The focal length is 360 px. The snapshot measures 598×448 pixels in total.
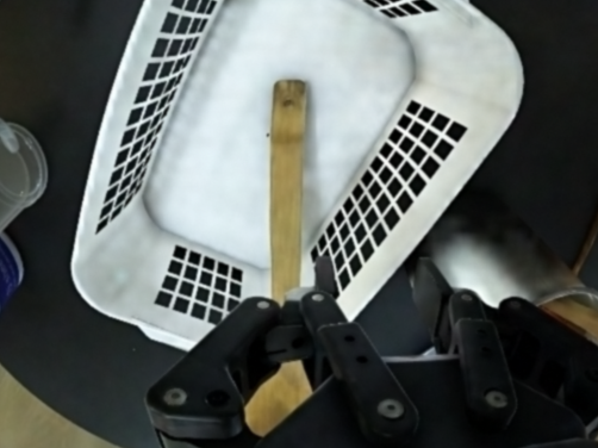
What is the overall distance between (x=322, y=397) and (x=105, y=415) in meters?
0.654

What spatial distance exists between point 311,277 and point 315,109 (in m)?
0.145

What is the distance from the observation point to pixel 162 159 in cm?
29.3

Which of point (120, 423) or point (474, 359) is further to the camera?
point (120, 423)

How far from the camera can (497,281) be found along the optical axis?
0.735 ft

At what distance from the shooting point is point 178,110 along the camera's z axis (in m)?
0.272

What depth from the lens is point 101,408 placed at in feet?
1.701

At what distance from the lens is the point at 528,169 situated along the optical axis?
314 mm

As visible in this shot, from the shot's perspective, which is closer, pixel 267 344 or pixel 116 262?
pixel 267 344

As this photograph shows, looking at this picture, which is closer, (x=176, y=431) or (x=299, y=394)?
(x=176, y=431)

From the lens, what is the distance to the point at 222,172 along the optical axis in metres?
0.302

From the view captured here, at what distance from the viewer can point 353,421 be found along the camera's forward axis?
72 millimetres

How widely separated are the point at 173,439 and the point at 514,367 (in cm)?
11.7

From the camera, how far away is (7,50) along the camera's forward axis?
0.742 feet

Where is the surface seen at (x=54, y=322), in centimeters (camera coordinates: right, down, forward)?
(-33.1, 13.4, 40.1)

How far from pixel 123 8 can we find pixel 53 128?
0.416 feet

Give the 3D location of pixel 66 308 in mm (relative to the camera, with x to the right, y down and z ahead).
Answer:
(-295, 107, 386)
